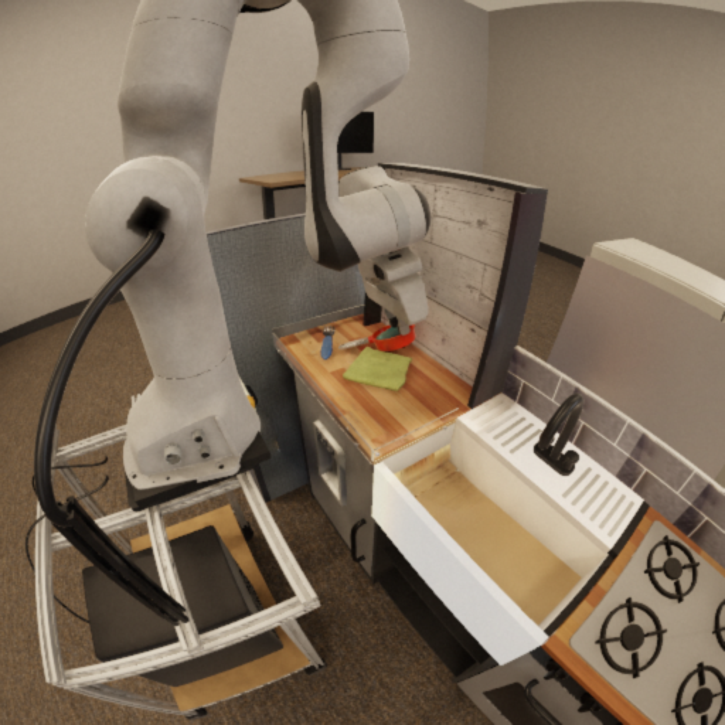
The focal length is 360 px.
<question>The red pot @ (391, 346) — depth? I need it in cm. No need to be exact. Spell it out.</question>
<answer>sixty-nine centimetres</answer>
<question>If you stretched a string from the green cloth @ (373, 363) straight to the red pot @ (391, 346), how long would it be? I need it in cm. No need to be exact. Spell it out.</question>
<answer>five centimetres</answer>
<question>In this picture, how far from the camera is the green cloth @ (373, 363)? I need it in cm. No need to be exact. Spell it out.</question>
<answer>sixty-seven centimetres</answer>
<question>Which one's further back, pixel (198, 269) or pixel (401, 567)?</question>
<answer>pixel (401, 567)</answer>
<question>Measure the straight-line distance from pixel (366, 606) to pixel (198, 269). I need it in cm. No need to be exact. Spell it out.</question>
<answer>eighty-three centimetres</answer>
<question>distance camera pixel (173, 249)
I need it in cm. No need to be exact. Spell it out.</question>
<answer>twenty-six centimetres</answer>
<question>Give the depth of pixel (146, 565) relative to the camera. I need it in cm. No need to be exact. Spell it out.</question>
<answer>forty-one centimetres</answer>
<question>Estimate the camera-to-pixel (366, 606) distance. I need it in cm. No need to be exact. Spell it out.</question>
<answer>seventy-five centimetres</answer>
